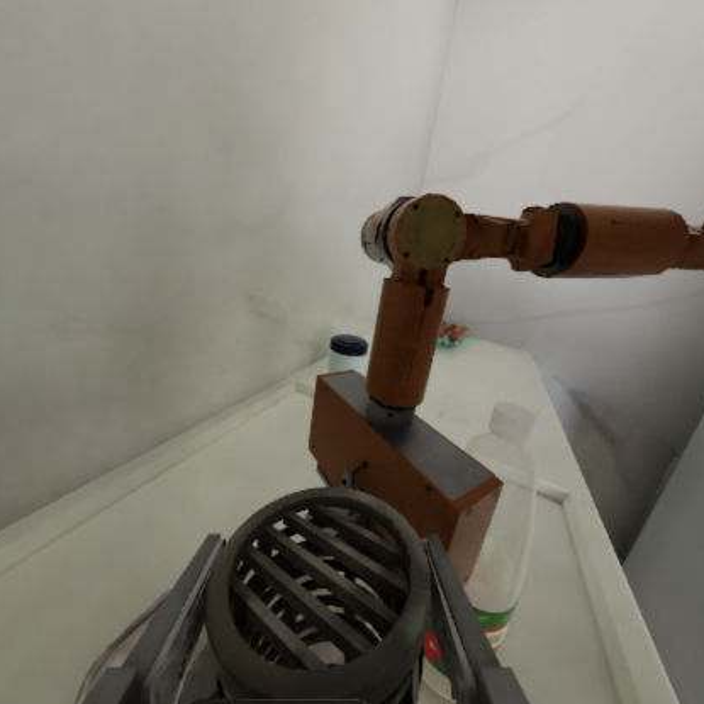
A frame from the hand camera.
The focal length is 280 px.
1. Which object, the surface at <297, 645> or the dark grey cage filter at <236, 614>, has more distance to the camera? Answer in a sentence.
Of the surface at <297, 645> and the dark grey cage filter at <236, 614>, the one farther from the camera is the dark grey cage filter at <236, 614>.
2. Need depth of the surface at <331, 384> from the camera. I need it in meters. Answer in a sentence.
From the viewpoint of this photo, the surface at <331, 384> is 0.249 meters away.
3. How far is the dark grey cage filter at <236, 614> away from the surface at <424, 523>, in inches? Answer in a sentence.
Measured point to point, the dark grey cage filter at <236, 614> and the surface at <424, 523> are 4.1 inches apart.
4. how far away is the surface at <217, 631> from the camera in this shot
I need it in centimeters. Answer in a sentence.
The estimated depth of the surface at <217, 631> from the camera is 7.8 centimeters.
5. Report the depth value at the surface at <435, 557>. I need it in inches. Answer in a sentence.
Relative to the camera, the surface at <435, 557> sits at a depth of 3.9 inches.
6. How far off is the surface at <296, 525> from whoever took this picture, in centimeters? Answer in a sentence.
From the viewpoint of this photo, the surface at <296, 525> is 11.9 centimeters away.
